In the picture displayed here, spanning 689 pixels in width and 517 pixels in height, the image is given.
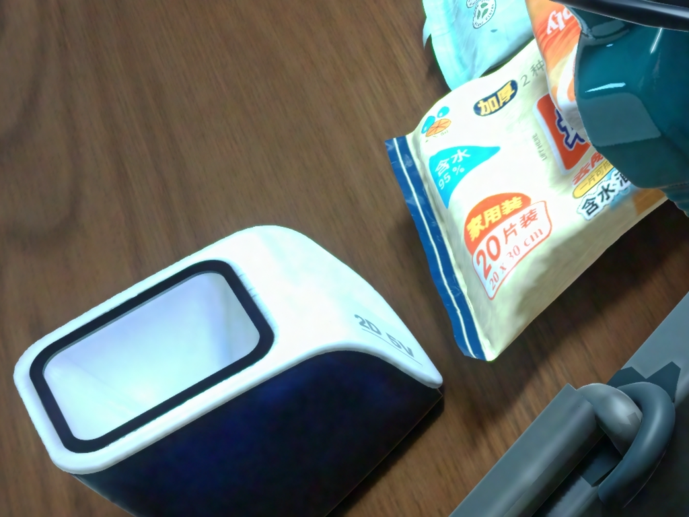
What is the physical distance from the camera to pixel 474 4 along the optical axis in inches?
40.33

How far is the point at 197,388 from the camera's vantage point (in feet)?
2.989

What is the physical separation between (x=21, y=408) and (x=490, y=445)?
283 mm

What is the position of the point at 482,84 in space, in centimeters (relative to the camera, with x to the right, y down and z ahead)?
(4.9, -6.2, 97.4)

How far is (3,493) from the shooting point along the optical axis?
3.617 feet

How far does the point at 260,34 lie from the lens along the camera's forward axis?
1171 millimetres

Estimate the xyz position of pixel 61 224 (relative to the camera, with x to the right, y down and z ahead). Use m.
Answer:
(-0.124, -0.015, 1.194)

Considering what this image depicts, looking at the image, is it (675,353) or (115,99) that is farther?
(115,99)

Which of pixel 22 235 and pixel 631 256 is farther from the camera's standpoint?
pixel 22 235

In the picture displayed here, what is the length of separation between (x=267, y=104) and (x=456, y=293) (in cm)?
23.5

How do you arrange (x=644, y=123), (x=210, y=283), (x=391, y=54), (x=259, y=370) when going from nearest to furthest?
(x=644, y=123) < (x=259, y=370) < (x=210, y=283) < (x=391, y=54)

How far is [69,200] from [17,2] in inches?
7.25

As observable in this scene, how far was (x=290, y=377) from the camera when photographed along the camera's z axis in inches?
35.79

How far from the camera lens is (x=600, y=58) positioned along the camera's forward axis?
746 mm

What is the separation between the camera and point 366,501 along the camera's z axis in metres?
0.941

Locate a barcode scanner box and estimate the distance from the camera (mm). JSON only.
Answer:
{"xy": [202, 357], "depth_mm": 970}

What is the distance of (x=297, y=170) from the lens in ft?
3.577

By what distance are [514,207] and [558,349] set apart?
0.165ft
